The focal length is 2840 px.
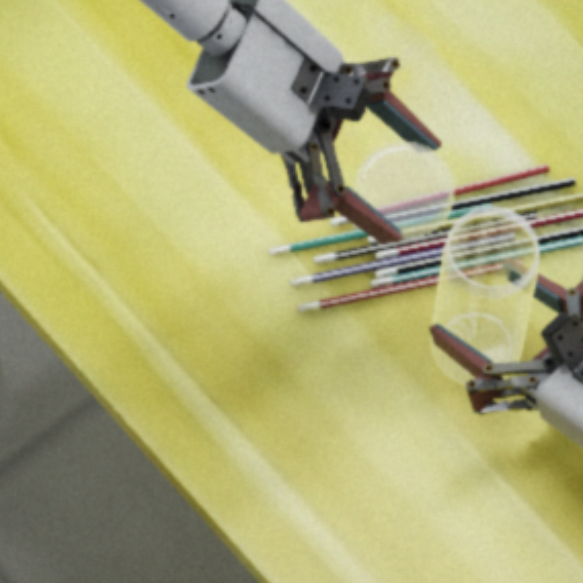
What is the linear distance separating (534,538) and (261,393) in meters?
0.239

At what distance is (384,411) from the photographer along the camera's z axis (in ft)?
7.164

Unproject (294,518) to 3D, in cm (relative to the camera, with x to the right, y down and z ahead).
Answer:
(0.2, 17.1, 214.7)

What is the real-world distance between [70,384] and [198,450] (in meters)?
0.846

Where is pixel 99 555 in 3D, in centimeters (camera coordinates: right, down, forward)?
(-19.6, 27.0, 291.9)

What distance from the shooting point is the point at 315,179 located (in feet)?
6.369

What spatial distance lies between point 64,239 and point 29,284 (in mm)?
47

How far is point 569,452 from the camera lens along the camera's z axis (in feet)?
7.114

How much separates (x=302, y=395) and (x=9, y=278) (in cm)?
25.0

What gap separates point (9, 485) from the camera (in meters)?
2.952

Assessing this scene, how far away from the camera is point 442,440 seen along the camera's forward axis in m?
2.173

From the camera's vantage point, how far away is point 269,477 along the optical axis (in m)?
2.161

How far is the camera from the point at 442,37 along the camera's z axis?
7.628 ft

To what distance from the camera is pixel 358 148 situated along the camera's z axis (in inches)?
89.82

